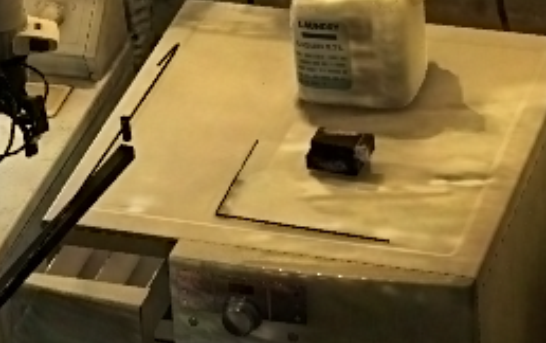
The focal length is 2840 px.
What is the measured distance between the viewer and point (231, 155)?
440.0 centimetres

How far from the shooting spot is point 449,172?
4315 mm

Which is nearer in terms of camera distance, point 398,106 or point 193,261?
point 193,261

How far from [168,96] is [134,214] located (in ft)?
1.058

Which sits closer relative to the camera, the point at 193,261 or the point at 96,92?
the point at 193,261

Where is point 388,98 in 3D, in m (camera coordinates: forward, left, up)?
(4.450, -0.181, 0.114)

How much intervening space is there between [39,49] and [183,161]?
0.327m

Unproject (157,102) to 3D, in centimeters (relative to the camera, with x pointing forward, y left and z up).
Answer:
(453.8, 18.4, 11.0)

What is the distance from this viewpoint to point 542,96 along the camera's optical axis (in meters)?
4.458

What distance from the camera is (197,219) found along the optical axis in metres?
4.271

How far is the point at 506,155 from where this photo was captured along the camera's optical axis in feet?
14.221

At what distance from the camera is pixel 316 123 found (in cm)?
445.2

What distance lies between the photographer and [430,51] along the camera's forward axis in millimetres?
4594

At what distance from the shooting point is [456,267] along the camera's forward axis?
4.115 m

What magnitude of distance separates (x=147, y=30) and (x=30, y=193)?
57.6 centimetres

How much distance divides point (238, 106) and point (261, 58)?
14.3cm
